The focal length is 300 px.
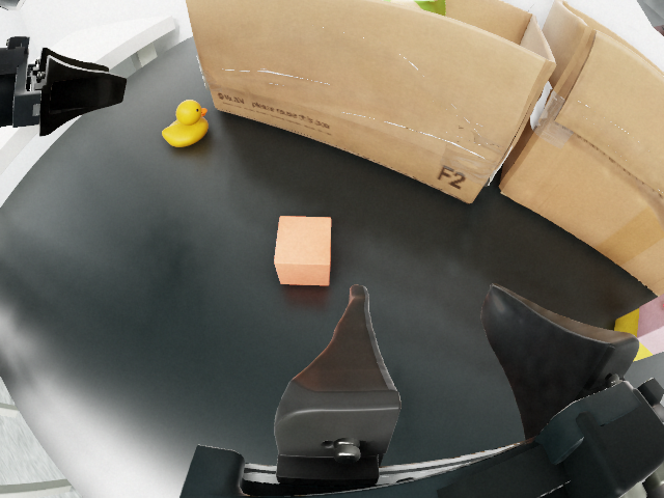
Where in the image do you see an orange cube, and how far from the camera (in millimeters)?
[298, 254], 182 millimeters

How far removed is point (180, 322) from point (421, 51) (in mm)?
247

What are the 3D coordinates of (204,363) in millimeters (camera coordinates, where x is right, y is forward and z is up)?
(-86, 180, -78)

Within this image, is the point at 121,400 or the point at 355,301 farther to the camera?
the point at 121,400

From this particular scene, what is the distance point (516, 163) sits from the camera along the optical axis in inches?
8.77

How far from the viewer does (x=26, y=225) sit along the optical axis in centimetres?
22.8

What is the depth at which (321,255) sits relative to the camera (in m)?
0.183

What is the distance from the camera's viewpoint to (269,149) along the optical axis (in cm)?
27.6

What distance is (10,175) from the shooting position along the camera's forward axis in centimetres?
89.8

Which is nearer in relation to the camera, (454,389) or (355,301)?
(355,301)

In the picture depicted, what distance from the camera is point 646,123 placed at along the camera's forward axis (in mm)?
110

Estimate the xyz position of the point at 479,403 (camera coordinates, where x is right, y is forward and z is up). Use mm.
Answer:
(103, 171, -107)

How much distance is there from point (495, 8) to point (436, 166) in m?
0.229

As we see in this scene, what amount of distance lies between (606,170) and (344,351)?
25.5 centimetres

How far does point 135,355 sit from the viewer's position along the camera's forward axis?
178 millimetres

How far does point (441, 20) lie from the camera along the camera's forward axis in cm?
13.1

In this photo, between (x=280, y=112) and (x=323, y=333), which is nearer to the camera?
(x=323, y=333)

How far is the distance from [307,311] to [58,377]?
0.227 m

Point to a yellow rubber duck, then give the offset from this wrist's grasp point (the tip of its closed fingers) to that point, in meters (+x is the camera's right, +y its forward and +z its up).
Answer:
(181, 132), offset (-0.200, 0.146, 0.145)
